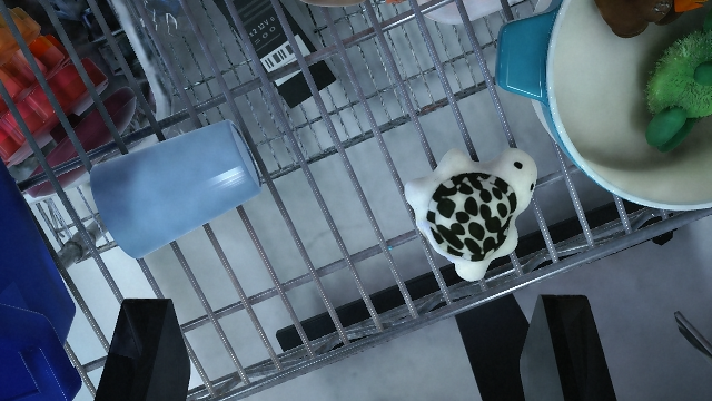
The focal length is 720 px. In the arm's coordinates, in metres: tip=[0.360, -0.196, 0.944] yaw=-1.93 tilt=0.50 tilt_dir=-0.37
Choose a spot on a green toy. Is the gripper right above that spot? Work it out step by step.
Green toy: pixel (683, 101)
Going straight down, the gripper lands at: (353, 38)
Error right in the picture ≈ 0.150 m
Error up in the picture ≈ 0.006 m (measured parallel to the ground, though from here the point appears below the landing spot)
Picture right, in the arm's axes = (cos(yaw), sin(yaw)) = (cos(-1.93), sin(-1.93)) = (-0.352, -0.936)
Picture up, in the arm's axes = (-sin(yaw), cos(yaw)) = (0.936, -0.352)
Move = error right × picture right + error up × picture up = 0.150 × (-0.352, -0.936) + 0.006 × (0.936, -0.352) = (-0.047, -0.143) m
Target = tip + move = (0.360, -0.196) + (-0.047, -0.143) = (0.313, -0.339) m
Distance to move = √((-0.047)² + (-0.143)²) = 0.151 m
Lined up (within 0.02 m)? 0.151 ≥ 0.02, so no
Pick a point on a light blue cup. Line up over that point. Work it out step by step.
Light blue cup: pixel (141, 195)
Going straight down, the gripper lands at: (353, 38)
Error right in the picture ≈ -0.095 m
Error up in the picture ≈ -0.031 m
Picture right, in the arm's axes = (cos(yaw), sin(yaw)) = (cos(-1.93), sin(-1.93)) = (-0.352, -0.936)
Picture up, in the arm's axes = (-sin(yaw), cos(yaw)) = (0.936, -0.352)
Move = error right × picture right + error up × picture up = -0.095 × (-0.352, -0.936) + (-0.031) × (0.936, -0.352) = (0.004, 0.100) m
Target = tip + move = (0.360, -0.196) + (0.004, 0.100) = (0.364, -0.096) m
Distance to move = √(0.004² + 0.100²) = 0.100 m
Lined up before the move (within 0.02 m)? 0.100 ≥ 0.02, so no
